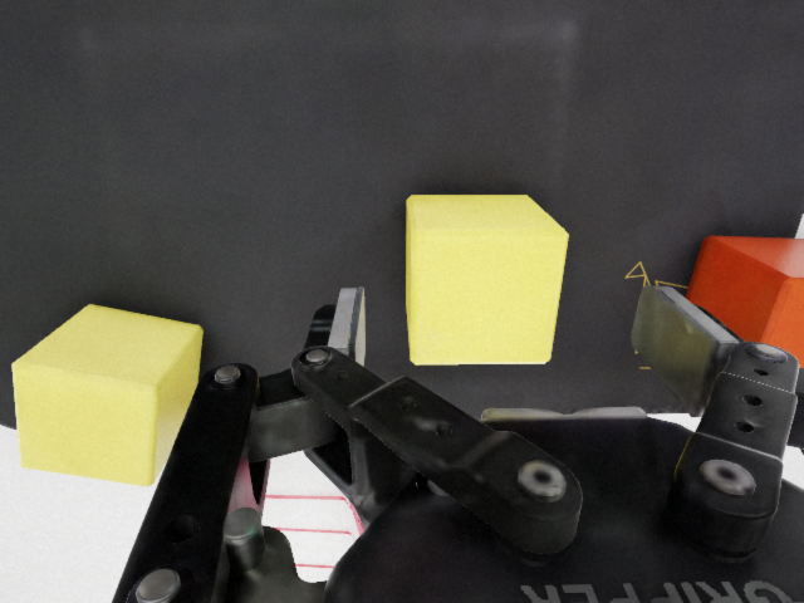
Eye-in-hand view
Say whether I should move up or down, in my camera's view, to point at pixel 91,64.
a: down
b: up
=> b
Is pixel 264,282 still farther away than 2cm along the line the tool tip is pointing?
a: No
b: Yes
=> b
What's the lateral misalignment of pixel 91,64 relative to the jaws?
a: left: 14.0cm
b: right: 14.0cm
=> a
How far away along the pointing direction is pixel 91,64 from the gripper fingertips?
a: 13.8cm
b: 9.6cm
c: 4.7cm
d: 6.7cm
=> c
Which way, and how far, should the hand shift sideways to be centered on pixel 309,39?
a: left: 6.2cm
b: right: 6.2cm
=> a
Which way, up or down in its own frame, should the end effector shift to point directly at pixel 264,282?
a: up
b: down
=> b
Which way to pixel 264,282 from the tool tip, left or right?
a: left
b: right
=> a
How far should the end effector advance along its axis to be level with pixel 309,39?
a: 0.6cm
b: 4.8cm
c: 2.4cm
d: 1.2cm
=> b
